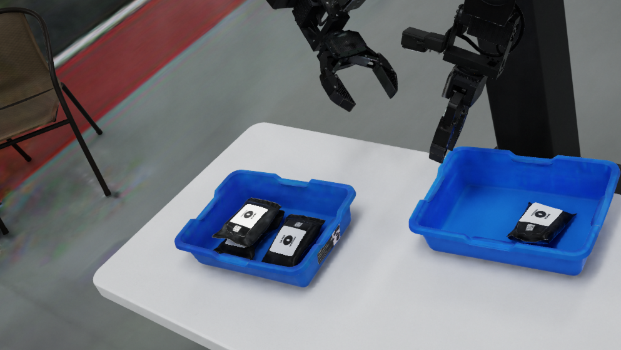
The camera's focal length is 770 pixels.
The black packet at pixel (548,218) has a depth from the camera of 1.35 m.
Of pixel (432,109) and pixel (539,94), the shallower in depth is pixel (539,94).
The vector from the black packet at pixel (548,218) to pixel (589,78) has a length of 1.79 m.
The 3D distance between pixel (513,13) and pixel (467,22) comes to 0.07 m.
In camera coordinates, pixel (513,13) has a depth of 1.22 m.
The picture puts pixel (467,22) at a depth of 1.25 m.
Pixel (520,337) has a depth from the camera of 1.22 m.
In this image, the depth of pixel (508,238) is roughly 1.39 m.
